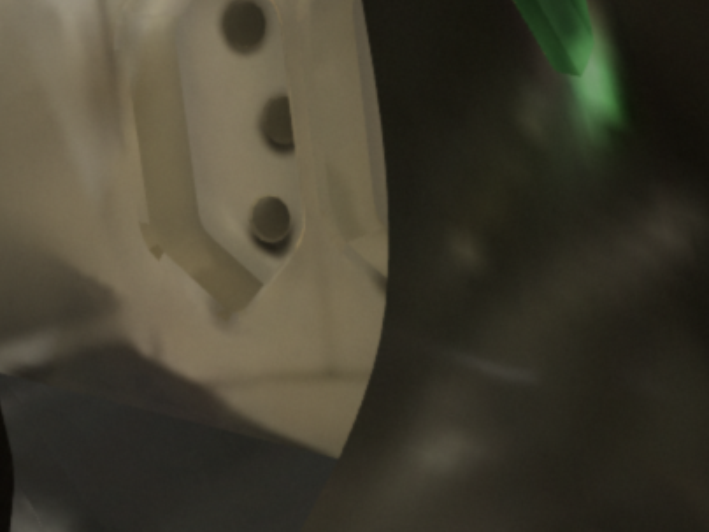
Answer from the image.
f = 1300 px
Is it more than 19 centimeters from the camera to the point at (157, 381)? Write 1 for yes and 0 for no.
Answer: 0
